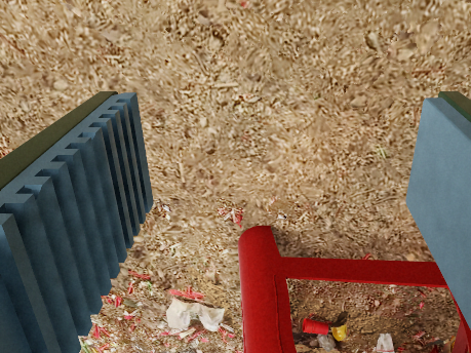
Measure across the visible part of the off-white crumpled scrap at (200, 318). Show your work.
True size ~ 7.1 cm
Endpoints: (167, 310), (220, 323)
Apparent size = sqrt((220 - 167)**2 + (323 - 310)**2) = 55 px
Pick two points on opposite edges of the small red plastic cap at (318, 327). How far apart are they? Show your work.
True size ~ 3.4 cm
Endpoints: (302, 324), (328, 329)
Apparent size = sqrt((328 - 302)**2 + (329 - 324)**2) = 26 px
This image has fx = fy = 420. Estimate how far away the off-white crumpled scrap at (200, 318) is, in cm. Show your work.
Depth = focal length * true size / apparent size = 420 * 7.1 / 55 = 54.2 cm
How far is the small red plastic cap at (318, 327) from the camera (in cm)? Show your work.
Depth = focal length * true size / apparent size = 420 * 3.4 / 26 = 54.9 cm
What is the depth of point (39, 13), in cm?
38.4
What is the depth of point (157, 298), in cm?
54.7
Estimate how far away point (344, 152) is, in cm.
43.9
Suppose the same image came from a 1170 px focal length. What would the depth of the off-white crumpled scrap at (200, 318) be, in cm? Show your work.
Depth = focal length * true size / apparent size = 1170 * 7.1 / 55 = 151.0 cm
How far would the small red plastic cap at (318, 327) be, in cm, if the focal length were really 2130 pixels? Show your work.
Depth = focal length * true size / apparent size = 2130 * 3.4 / 26 = 278.5 cm
